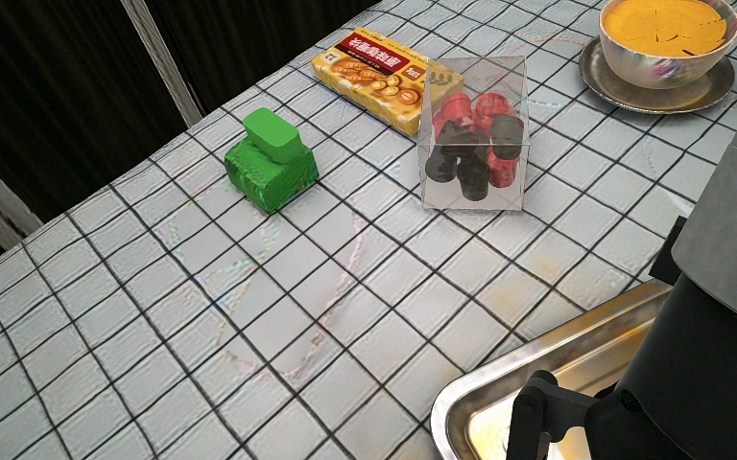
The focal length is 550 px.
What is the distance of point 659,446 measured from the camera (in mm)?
195

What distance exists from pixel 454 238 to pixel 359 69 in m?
0.230

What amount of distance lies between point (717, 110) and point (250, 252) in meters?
0.441

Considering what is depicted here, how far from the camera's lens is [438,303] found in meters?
0.422

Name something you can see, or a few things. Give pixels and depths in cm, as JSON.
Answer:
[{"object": "bowl", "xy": [684, 71], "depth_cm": 48.2}, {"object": "clear plastic box", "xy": [466, 108], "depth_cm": 44.1}, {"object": "green toy block", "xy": [273, 177], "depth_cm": 48.4}]

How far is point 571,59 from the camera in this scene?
579mm

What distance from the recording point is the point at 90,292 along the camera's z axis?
0.477 meters

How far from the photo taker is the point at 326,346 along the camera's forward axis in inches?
16.16

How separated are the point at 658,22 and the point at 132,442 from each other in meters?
0.575

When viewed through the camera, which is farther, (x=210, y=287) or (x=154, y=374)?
(x=210, y=287)

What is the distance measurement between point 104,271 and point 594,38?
0.530 metres

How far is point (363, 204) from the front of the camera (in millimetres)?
496

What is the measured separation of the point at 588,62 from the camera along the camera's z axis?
56.4cm

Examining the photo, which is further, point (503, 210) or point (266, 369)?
point (503, 210)

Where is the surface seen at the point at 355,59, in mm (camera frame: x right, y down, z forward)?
(-14, -183, 594)

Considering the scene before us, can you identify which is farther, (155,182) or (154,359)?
(155,182)

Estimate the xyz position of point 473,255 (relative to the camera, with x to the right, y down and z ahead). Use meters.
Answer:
(0.085, 0.020, 0.445)

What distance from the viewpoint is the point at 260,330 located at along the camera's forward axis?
17.01 inches
